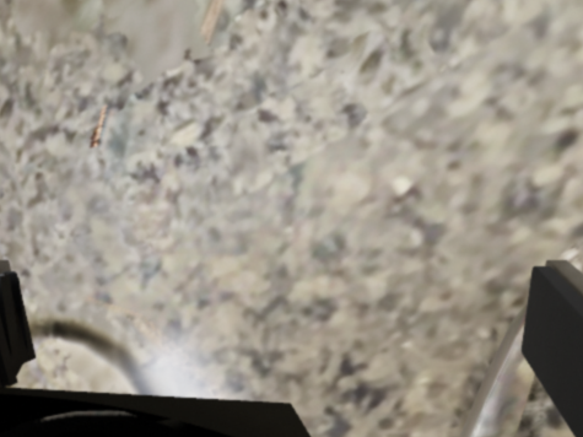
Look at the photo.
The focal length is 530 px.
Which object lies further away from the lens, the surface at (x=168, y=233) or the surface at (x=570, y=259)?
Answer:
the surface at (x=168, y=233)
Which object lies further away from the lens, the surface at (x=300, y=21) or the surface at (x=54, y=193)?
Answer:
the surface at (x=54, y=193)
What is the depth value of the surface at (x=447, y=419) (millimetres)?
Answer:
178mm
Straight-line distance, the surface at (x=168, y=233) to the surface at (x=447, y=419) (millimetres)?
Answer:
117mm
